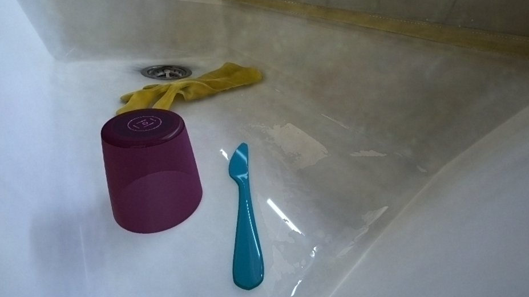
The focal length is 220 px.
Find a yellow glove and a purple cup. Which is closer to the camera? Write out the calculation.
Yellow glove: pixel (209, 82), depth ≈ 44.5 cm
Purple cup: pixel (150, 185), depth ≈ 15.9 cm
Compare the depths: 15.9 < 44.5
Answer: purple cup
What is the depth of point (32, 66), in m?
0.29
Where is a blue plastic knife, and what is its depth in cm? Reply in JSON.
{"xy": [238, 170], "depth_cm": 24.9}
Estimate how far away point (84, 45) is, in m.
0.50
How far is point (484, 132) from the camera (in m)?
0.24
